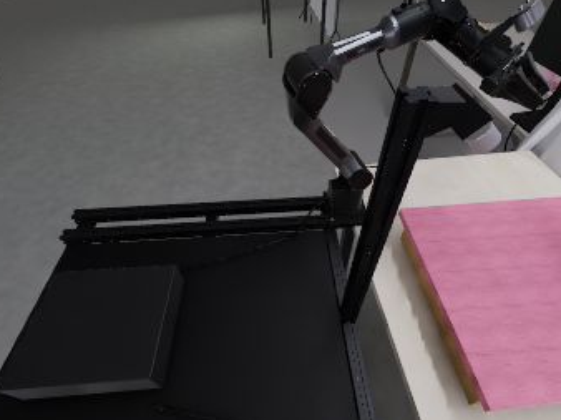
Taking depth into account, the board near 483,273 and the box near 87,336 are 31.5 inches apart.
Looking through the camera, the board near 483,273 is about 24.0 inches away.
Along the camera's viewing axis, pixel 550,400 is 18.1 inches out.
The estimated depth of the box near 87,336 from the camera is 23.5 inches.
